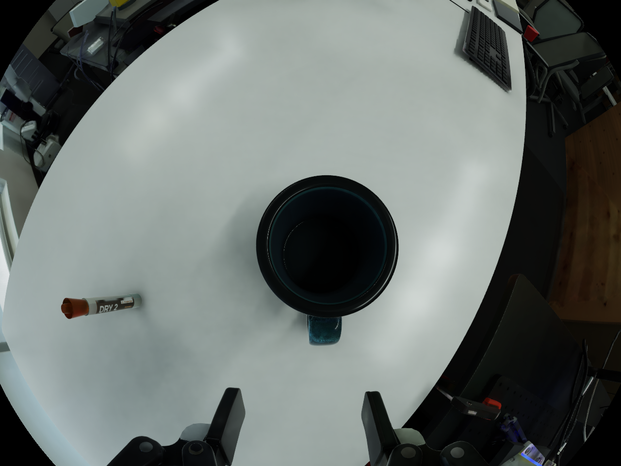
What's the depth of the dark blue mug at column 347, row 262 in this frame? Reply in plain English. Answer: The dark blue mug at column 347, row 262 has a depth from the camera of 241 mm.
I'm checking: the spot at pixel column 345, row 421 further than 470 mm from the camera? Yes or no? Answer: no
What's the distance to the keyboard at column 494, row 46 from the camera position? Reply in plain English. Answer: Relative to the camera, the keyboard at column 494, row 46 sits at a depth of 344 mm.
farther from camera: the spot at pixel column 490, row 216 or the spot at pixel column 121, row 348? Reply in plain English. Answer: Of the two, the spot at pixel column 490, row 216 and the spot at pixel column 121, row 348, the farther is the spot at pixel column 490, row 216.
